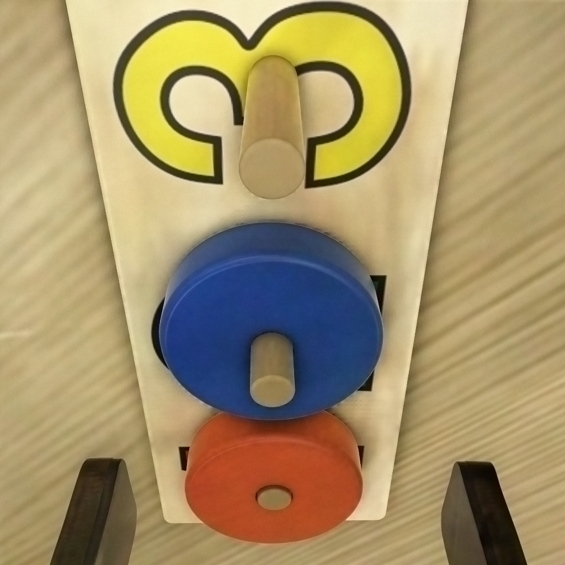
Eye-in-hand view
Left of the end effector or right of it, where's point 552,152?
Right

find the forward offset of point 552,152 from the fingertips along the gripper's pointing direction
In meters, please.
0.020 meters

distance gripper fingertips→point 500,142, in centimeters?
7.4 centimeters

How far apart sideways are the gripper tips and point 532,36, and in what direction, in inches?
Right by 1.5 inches

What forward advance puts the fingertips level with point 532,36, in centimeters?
2.1 centimeters

